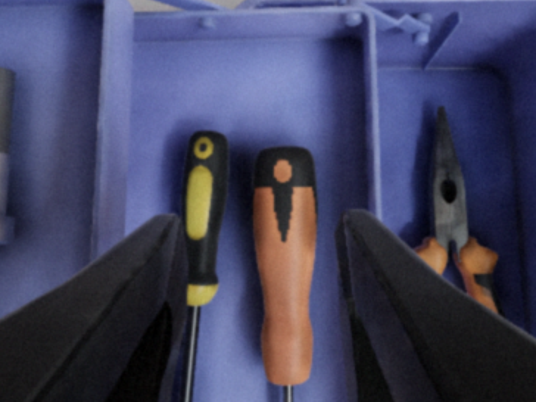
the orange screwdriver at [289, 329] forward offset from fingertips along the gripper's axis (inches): 1.5
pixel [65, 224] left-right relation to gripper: left
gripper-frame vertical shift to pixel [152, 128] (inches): down 1.0
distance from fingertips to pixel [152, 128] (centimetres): 11.3
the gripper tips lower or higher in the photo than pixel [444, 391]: higher
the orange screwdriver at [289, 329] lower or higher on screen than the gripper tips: lower
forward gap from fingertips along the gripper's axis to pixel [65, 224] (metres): 0.050
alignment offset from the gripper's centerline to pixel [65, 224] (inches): left 2.6, down 1.4
